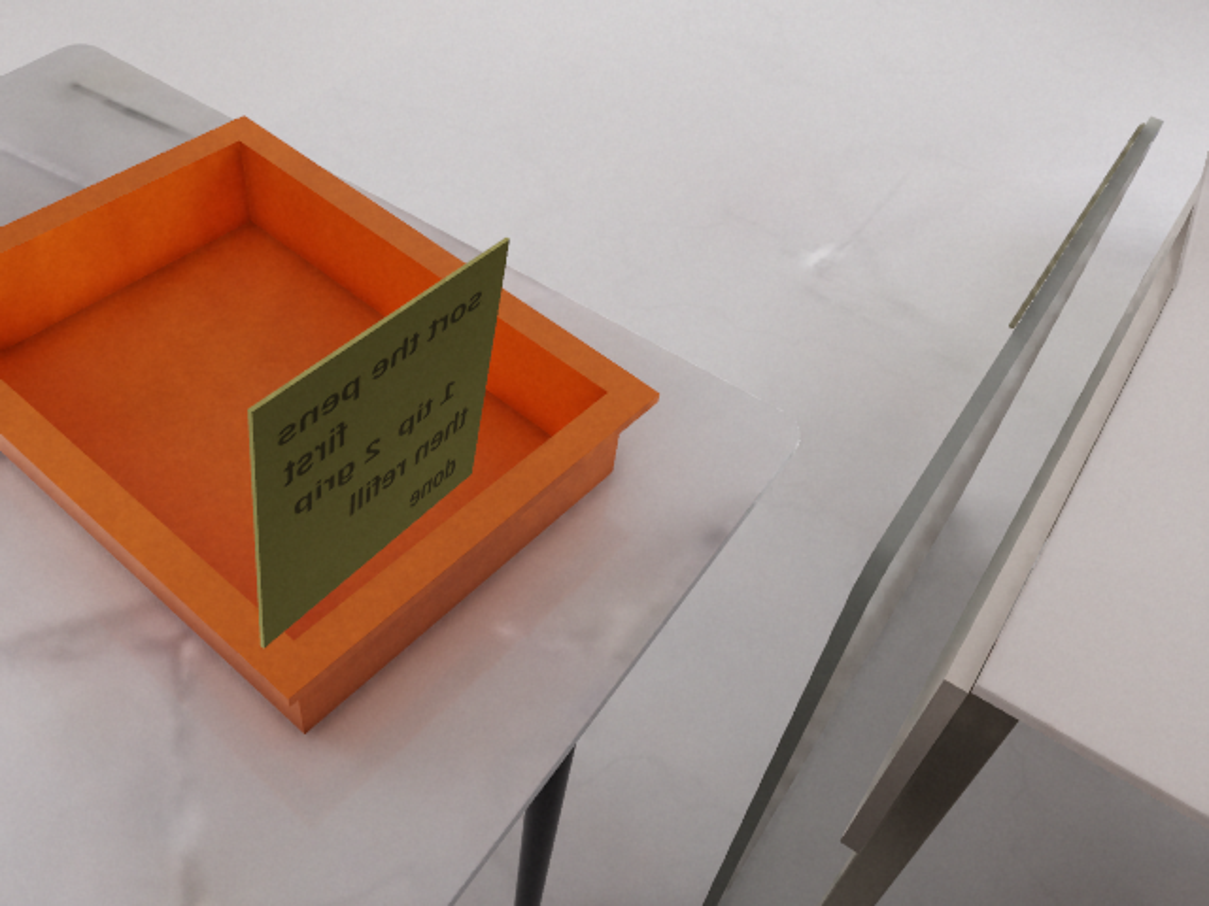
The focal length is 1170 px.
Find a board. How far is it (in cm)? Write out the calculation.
Pixel: (1089, 233)
Endpoints: (740, 823), (1156, 119)
Apparent size = sqrt((1156 - 740)**2 + (823 - 119)**2) = 818 px
True size ~ 82.0 cm
Depth = focal length * true size / apparent size = 1170 * 82.0 / 818 = 117.3 cm
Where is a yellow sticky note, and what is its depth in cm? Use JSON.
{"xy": [374, 414], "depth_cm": 24.2}
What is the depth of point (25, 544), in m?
0.663
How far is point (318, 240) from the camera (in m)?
0.812
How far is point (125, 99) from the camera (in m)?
0.948
